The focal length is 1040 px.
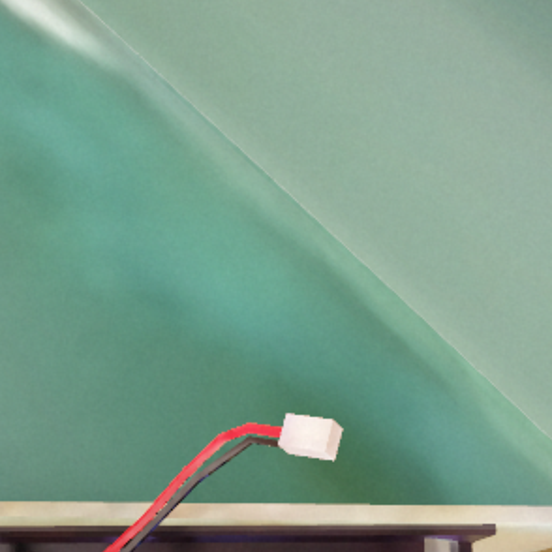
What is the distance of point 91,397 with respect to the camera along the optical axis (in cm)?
30.1

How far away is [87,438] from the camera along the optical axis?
29.8 centimetres

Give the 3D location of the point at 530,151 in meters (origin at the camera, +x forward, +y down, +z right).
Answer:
(0.348, -0.041, 0.084)

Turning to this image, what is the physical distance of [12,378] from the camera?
30.1 cm

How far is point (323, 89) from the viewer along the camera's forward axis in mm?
349

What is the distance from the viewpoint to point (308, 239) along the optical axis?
316mm

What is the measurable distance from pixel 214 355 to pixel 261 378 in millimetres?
15

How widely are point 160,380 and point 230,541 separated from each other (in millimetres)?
140

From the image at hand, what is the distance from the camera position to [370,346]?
30.8 cm

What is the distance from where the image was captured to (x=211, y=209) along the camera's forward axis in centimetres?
31.6

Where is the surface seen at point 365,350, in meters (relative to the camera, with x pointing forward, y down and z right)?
(0.308, 0.022, 0.026)

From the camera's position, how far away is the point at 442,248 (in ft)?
1.110

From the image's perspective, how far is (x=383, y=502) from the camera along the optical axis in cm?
29.8

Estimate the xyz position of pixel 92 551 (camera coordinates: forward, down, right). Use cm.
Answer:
(16.6, 4.4, -2.9)
